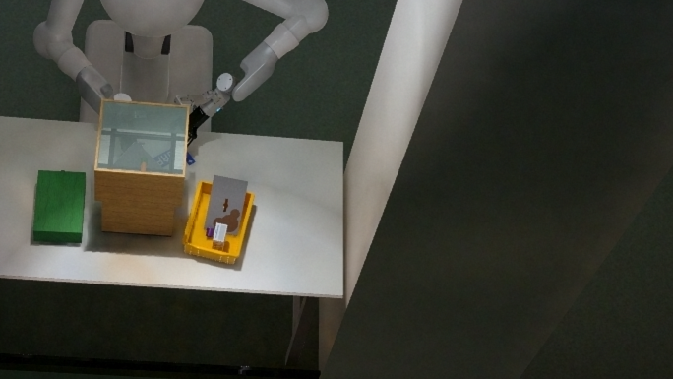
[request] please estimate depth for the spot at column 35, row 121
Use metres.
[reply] 4.64 metres.
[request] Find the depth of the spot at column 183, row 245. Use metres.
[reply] 4.51 metres.
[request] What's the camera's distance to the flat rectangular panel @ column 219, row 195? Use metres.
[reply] 4.54 metres.
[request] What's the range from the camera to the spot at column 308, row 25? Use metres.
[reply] 4.52 metres.
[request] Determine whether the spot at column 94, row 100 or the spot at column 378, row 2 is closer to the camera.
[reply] The spot at column 94, row 100.
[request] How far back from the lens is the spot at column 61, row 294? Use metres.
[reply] 5.17 metres.
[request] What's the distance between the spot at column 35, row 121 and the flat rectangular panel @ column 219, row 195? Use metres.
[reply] 0.66 metres.
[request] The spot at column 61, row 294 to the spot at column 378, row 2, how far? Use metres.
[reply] 1.84 metres.
